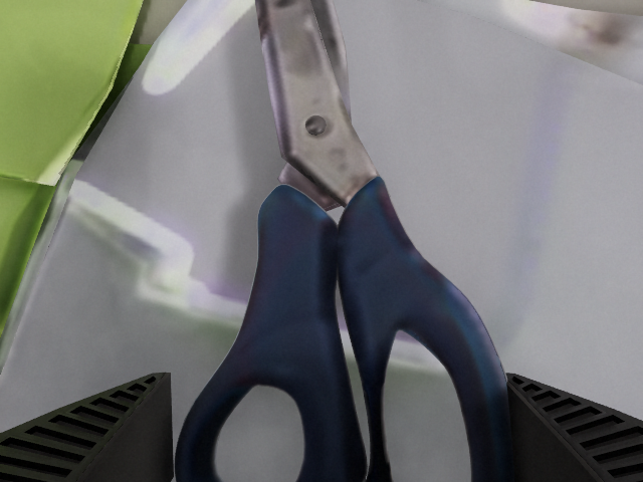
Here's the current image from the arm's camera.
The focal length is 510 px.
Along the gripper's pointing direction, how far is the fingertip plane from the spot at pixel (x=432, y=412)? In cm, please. 5.3 centimetres
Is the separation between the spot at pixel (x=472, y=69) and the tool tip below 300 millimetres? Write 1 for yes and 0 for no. 1
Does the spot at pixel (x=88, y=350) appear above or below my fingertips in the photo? above
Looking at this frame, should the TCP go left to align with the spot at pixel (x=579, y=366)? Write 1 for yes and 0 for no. 0
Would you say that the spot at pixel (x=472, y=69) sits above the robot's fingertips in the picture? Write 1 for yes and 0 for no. 1
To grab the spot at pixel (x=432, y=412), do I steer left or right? right
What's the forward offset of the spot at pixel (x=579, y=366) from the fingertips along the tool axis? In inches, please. 2.3 inches
